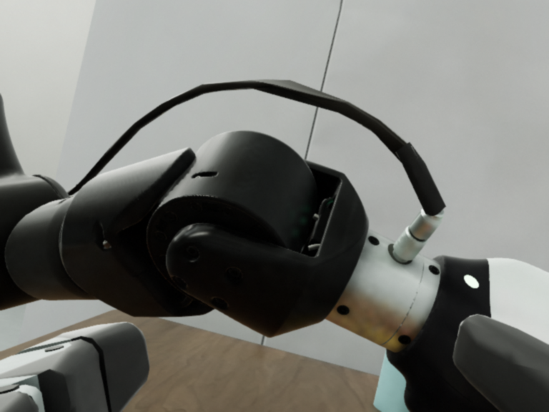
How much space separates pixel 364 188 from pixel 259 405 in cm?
39.3

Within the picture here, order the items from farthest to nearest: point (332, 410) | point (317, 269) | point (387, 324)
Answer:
point (332, 410) > point (387, 324) > point (317, 269)

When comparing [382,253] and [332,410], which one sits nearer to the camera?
[382,253]

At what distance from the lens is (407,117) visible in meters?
0.905

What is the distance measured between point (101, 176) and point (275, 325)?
0.410ft

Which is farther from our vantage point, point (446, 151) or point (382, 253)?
point (446, 151)

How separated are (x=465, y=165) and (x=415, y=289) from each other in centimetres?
68.6

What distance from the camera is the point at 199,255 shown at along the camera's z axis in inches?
9.20

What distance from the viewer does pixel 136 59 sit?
96.2 centimetres

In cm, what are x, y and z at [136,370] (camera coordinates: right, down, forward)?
(-2.9, 3.5, 12.4)

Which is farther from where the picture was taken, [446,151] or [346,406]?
[446,151]

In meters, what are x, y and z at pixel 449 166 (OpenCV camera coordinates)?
(0.266, -0.060, 0.895)

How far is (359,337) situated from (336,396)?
0.178 metres

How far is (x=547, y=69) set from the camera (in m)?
0.883

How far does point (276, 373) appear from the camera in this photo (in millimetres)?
779

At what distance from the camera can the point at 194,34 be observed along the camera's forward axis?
0.950 meters

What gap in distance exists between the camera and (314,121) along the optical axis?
3.021ft

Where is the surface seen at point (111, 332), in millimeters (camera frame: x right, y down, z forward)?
(-33, 25, 119)

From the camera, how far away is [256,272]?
23.2 cm

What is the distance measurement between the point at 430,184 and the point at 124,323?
14.5 centimetres

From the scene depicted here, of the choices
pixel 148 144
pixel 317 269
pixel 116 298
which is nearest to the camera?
pixel 317 269

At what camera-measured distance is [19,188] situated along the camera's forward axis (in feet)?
1.313

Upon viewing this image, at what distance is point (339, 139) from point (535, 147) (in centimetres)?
29.1
